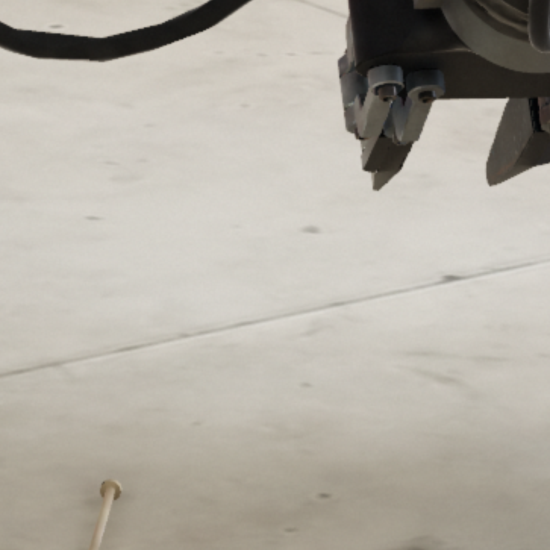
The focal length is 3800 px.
The depth at the spot at column 490, row 49 is 105 cm.
From the viewpoint of this photo, the spot at column 435, row 59 is 108 cm away.
The spot at column 490, row 49 and the long tan fastener at column 108, row 490 sit about 40 cm from each other.
Of the pair the long tan fastener at column 108, row 490 and the spot at column 490, row 164, the one farther out is the long tan fastener at column 108, row 490.
Seen from the camera, the spot at column 397, row 37 lies at a depth of 107 cm.
The direct distance between the spot at column 435, row 59 and the spot at column 490, row 164 works out to 12 cm.
Straight-line distance, the spot at column 414, row 123 to the spot at column 397, row 37: 4 cm.
